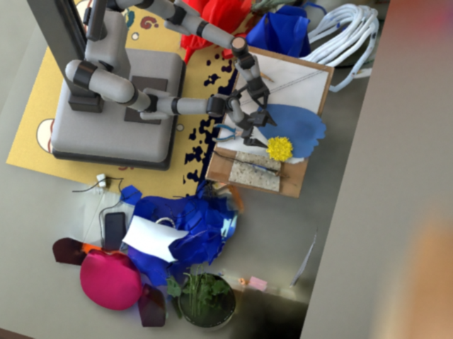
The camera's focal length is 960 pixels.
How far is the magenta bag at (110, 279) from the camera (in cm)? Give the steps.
Physical size ≈ 25.1 cm
Edges: (80, 275), (142, 285)
Apparent size = √((142 - 80)² + (285 - 275)²) = 63 px
Distance = focal length · physical size / apparent size = 960 · 25.1 / 63 = 382.5 cm
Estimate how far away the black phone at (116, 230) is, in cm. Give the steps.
Physical size ≈ 16.1 cm
Edges: (116, 211), (116, 250)
Apparent size = 250 - 211 = 39 px
Distance = focal length · physical size / apparent size = 960 · 16.1 / 39 = 396.3 cm
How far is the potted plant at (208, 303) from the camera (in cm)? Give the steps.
Physical size ≈ 23.6 cm
Edges: (188, 274), (224, 325)
Apparent size = √((224 - 188)² + (325 - 274)²) = 62 px
Distance = focal length · physical size / apparent size = 960 · 23.6 / 62 = 365.4 cm
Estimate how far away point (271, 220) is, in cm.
383.2
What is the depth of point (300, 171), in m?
3.570
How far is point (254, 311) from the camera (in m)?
3.714
